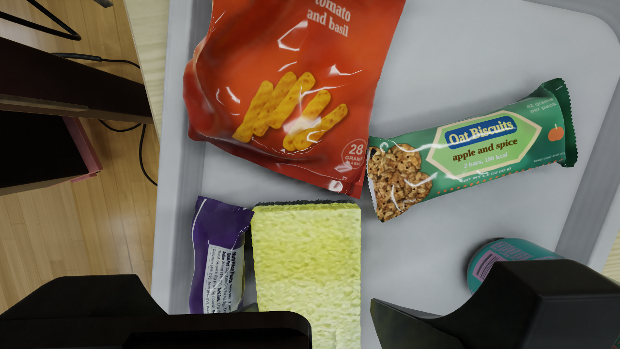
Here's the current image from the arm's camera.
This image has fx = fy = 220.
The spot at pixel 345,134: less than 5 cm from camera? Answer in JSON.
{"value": false}
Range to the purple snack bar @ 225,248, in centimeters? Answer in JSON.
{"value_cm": 13.0}
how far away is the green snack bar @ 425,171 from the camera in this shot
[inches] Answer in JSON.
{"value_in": 5.1}
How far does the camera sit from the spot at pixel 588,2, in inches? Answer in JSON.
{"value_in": 5.3}
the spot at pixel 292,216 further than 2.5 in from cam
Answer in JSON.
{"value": true}
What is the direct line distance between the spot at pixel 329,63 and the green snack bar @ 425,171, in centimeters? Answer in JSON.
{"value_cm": 8.3}
